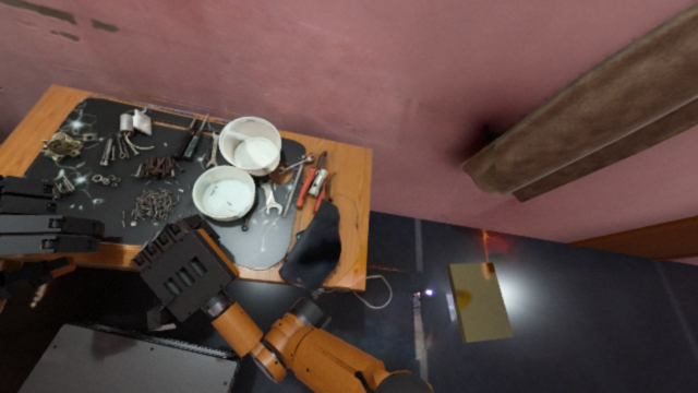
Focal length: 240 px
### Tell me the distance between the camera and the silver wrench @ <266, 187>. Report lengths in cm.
69.1 cm

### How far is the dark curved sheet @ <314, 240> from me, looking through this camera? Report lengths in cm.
62.6 cm

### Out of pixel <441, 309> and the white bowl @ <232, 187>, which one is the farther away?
Pixel <441, 309>

